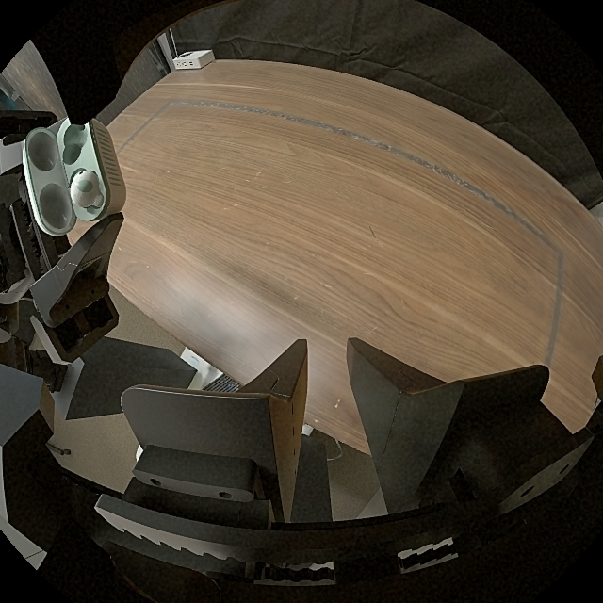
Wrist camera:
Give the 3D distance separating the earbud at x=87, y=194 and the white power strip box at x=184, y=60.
approx 93.7 cm

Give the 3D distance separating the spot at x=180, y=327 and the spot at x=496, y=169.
approx 67.1 cm

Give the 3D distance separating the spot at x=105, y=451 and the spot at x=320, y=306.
approx 172.1 cm

